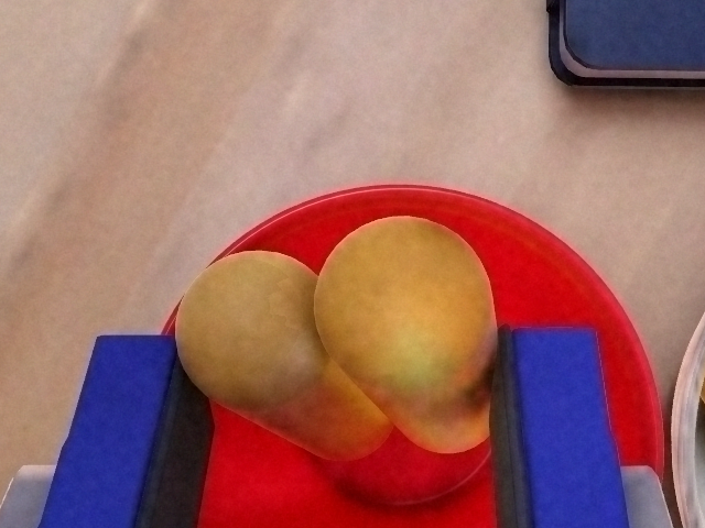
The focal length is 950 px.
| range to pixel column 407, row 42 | 22.4 cm |
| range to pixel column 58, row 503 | 9.8 cm |
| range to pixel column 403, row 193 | 13.8 cm |
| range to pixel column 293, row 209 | 13.9 cm |
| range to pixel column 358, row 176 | 22.3 cm |
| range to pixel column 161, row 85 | 22.7 cm |
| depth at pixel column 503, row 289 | 17.7 cm |
